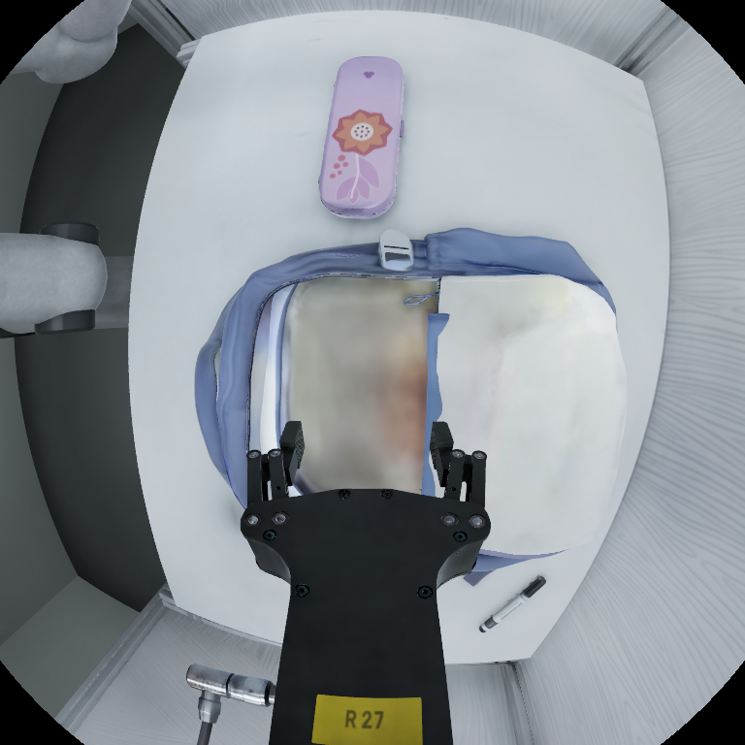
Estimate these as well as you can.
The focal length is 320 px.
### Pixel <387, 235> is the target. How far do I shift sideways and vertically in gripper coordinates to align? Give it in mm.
Go 18 millimeters to the right and 94 millimeters up.

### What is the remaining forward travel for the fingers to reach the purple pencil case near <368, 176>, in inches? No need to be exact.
8 inches along the approach axis.

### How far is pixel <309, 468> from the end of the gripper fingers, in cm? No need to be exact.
I'd put it at 23 centimeters.

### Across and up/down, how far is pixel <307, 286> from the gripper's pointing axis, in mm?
To line the gripper up with pixel <307, 286> in its own frame, it should move 68 millimeters to the left and 39 millimeters up.

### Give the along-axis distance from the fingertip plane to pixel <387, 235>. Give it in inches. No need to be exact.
That'd be 7 inches.

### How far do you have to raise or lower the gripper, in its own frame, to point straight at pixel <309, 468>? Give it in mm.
Move the gripper 161 millimeters down.

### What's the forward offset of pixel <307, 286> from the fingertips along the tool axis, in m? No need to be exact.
That'd be 0.21 meters.

